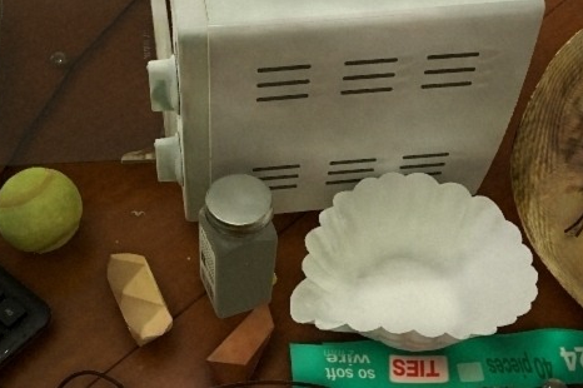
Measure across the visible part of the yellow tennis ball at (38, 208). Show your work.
Actual span ~ 6.2 cm
Endpoints: (38, 167), (38, 252)
Span in the image = 252 - 167 = 85 px
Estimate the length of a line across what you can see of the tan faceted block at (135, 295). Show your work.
Actual span ~ 3.0 cm
Endpoints: (118, 304), (157, 286)
Span in the image = sqrt((157 - 118)**2 + (304 - 286)**2) = 43 px
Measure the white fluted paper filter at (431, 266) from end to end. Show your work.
Actual span ~ 15.7 cm
Endpoints: (306, 234), (537, 293)
Span in the image = sqrt((537 - 306)**2 + (293 - 234)**2) = 238 px
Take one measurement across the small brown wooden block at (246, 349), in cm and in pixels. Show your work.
Actual span ~ 5.3 cm
Endpoints: (217, 380), (272, 322)
Span in the image = sqrt((272 - 217)**2 + (380 - 322)**2) = 80 px
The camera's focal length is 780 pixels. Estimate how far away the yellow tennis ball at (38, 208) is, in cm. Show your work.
Depth = focal length * actual span / span in the image = 780 * 6.2 / 85 = 56.9 cm
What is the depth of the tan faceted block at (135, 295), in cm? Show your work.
Depth = focal length * actual span / span in the image = 780 * 3.0 / 43 = 54.4 cm
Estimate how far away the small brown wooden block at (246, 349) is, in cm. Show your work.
Depth = focal length * actual span / span in the image = 780 * 5.3 / 80 = 51.7 cm
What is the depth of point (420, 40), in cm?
47.4
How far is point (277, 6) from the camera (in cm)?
46.6
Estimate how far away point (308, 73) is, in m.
0.480
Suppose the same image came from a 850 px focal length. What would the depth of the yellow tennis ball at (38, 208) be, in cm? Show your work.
Depth = focal length * actual span / span in the image = 850 * 6.2 / 85 = 62.0 cm
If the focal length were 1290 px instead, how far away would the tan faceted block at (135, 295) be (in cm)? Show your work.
Depth = focal length * actual span / span in the image = 1290 * 3.0 / 43 = 90.0 cm
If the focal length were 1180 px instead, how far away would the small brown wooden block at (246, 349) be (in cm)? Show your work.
Depth = focal length * actual span / span in the image = 1180 * 5.3 / 80 = 78.2 cm
